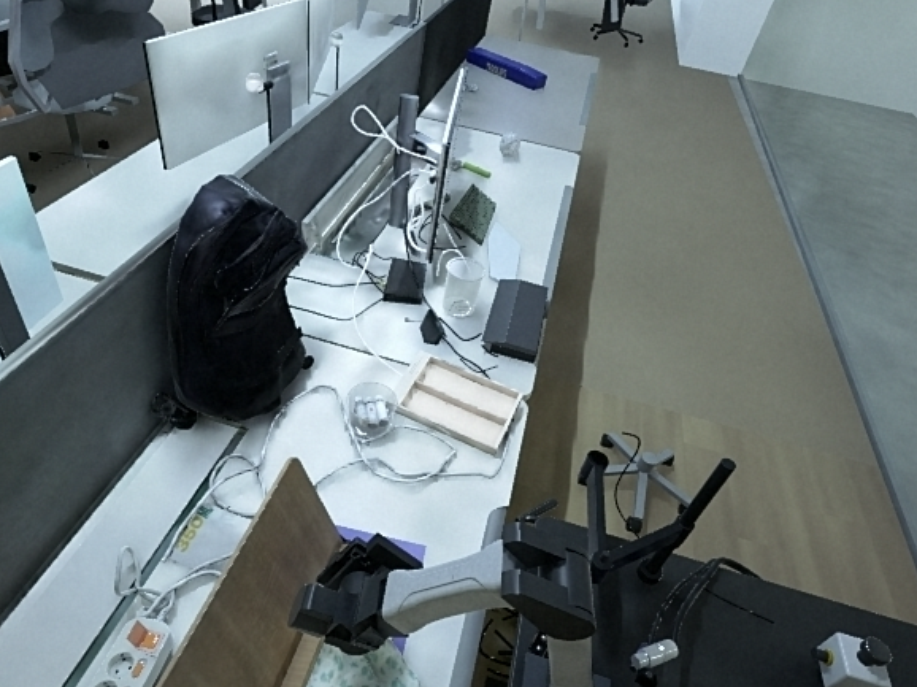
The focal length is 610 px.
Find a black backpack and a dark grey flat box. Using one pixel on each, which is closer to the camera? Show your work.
Black backpack: pixel (230, 303), depth ≈ 114.2 cm
Dark grey flat box: pixel (513, 332), depth ≈ 162.8 cm
Compare the depths: 114.2 < 162.8
Closer to the camera: black backpack
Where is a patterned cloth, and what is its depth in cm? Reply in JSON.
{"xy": [354, 686], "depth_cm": 95.7}
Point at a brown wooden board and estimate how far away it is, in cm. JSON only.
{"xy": [237, 630], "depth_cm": 85.8}
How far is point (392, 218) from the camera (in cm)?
202.9
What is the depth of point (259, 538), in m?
0.911
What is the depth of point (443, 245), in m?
2.011
